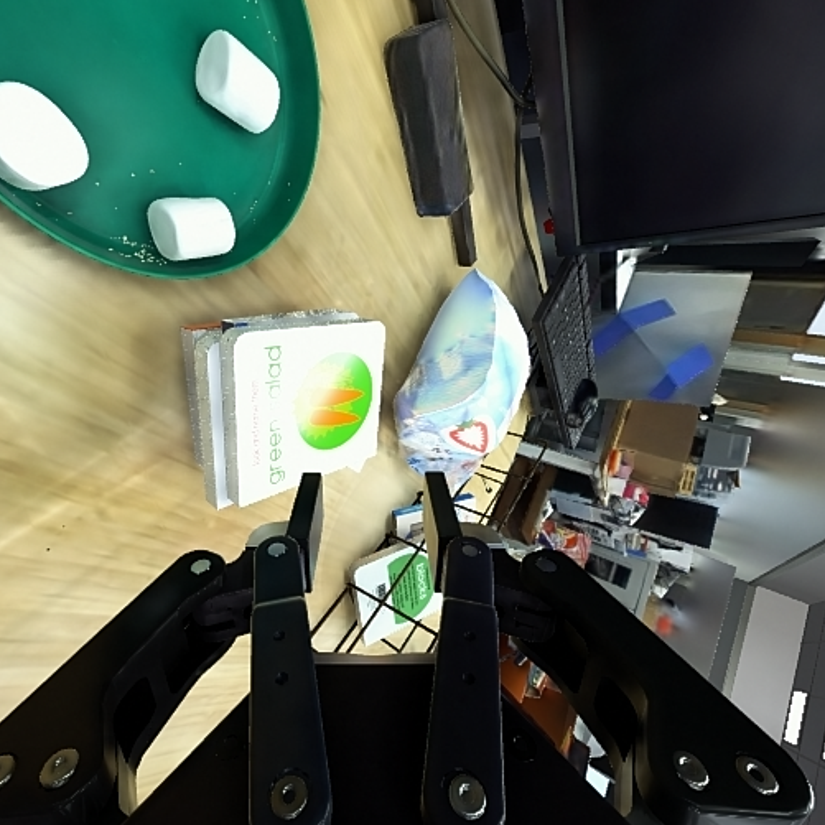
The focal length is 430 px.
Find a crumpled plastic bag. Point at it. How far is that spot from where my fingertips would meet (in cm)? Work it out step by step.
Where the fingertips would meet: pixel (372, 494), depth ≈ 16.2 cm
Crumpled plastic bag: pixel (471, 420), depth ≈ 35.4 cm
Forward = object depth − fingertip depth = 35.4 − 16.2 = 19.2 cm
Right of the fingertips ≈ 8.3 cm
Down from the fingertips ≈ -2.0 cm
Straight-line distance = √(forward² + right² + down²) = √(19.2² + 8.3² + (-2.0)²) = 21.0 cm
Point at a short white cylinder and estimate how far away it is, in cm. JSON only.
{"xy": [22, 132], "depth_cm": 14.5}
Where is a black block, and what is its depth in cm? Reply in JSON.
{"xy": [443, 186], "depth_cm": 35.0}
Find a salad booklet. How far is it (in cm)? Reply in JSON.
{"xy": [275, 384], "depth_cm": 21.2}
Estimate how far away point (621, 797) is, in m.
0.079
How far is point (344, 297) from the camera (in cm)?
33.4
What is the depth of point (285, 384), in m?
0.216
